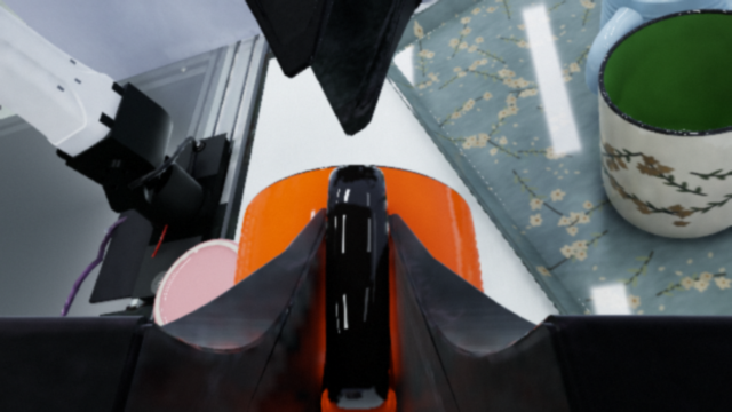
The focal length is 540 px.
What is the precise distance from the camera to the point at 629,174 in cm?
34.2

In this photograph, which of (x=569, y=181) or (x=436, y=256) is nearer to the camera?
(x=436, y=256)

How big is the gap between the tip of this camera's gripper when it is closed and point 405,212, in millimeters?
21

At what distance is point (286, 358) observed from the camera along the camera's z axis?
79 millimetres

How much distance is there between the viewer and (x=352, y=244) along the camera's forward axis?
0.378 ft

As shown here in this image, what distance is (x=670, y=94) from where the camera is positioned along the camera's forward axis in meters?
0.389

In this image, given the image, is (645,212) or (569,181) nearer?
(645,212)

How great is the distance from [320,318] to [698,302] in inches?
12.79

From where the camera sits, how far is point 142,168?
475 mm

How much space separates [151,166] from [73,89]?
0.085m

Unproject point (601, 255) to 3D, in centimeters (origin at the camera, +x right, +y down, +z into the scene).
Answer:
(17.1, 3.6, 39.1)

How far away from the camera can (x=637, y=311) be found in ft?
1.184

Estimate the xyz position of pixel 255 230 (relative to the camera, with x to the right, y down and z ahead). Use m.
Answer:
(-0.035, 0.008, 0.170)

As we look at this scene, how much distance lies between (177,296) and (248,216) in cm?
21.2

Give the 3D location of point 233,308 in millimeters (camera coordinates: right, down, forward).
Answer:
(-20, 15, 80)

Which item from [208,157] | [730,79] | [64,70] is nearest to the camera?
[730,79]

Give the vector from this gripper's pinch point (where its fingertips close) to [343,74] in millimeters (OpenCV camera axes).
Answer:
(-9, -65, 116)

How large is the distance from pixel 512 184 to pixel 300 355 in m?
0.386

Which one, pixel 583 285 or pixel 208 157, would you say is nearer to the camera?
pixel 583 285

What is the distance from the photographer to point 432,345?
7.2 centimetres

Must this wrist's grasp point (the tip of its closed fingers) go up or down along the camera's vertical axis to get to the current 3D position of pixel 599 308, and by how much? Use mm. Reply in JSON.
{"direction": "down", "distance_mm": 68}

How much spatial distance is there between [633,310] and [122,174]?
16.43 inches

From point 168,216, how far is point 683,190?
1.464ft

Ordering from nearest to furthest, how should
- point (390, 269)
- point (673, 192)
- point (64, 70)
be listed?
point (390, 269) → point (673, 192) → point (64, 70)

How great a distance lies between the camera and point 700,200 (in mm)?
330

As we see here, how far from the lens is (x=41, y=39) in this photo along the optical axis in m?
0.422

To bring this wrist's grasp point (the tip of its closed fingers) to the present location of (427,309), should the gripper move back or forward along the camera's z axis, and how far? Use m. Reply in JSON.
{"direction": "back", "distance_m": 0.062}
